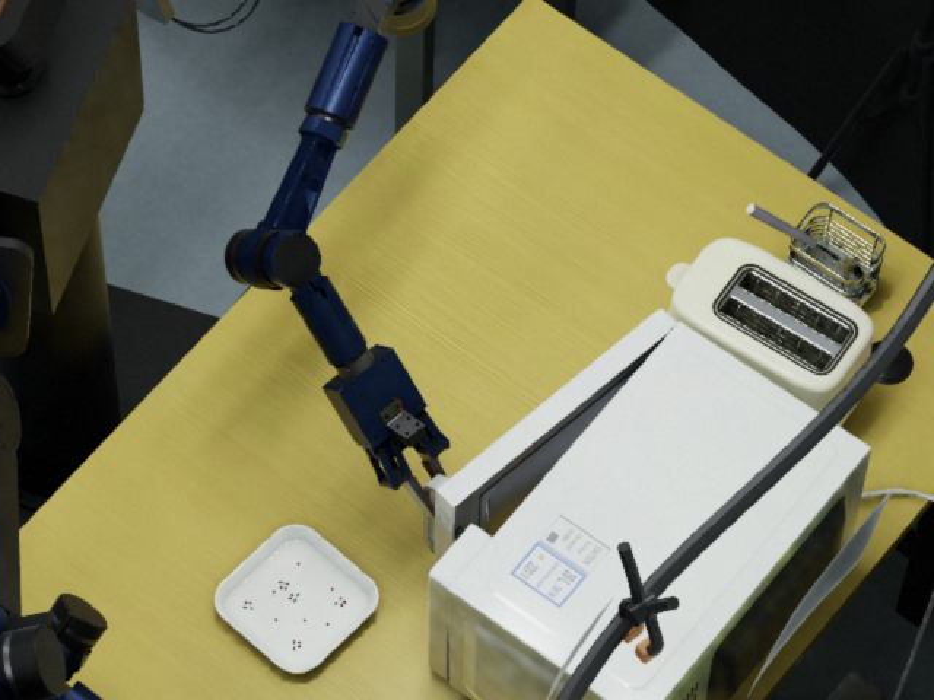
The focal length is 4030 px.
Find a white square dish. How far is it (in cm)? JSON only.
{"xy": [269, 605], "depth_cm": 460.8}
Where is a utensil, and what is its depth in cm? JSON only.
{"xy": [854, 269], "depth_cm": 479.5}
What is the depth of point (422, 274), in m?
4.826
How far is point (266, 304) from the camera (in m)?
4.806
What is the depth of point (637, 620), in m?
3.119
